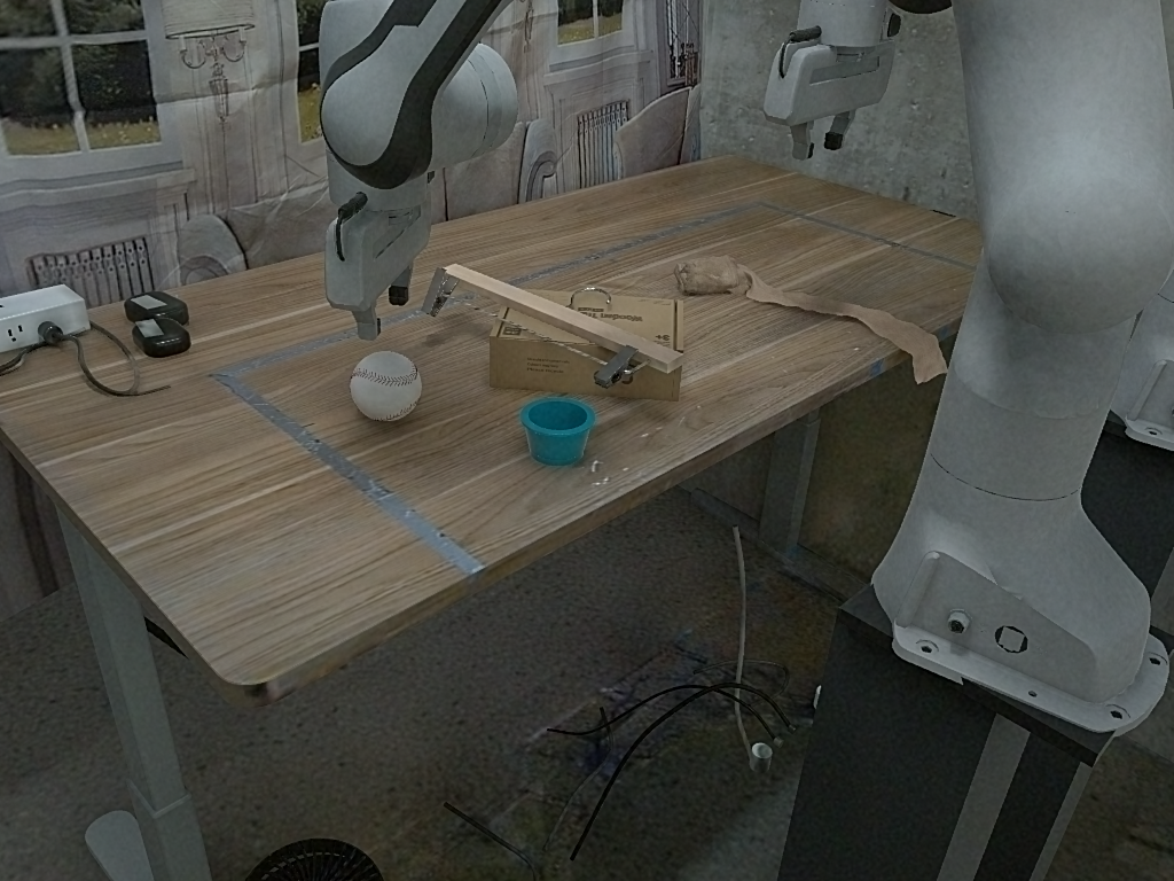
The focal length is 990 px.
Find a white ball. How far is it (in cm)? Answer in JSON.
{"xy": [393, 384], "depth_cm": 99.4}
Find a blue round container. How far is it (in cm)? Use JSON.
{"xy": [558, 415], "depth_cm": 101.1}
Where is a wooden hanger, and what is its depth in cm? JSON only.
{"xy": [533, 309], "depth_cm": 111.8}
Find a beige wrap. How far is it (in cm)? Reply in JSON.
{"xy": [715, 279], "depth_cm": 136.5}
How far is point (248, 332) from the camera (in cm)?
120.9
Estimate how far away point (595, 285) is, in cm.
139.2
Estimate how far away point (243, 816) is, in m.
1.595
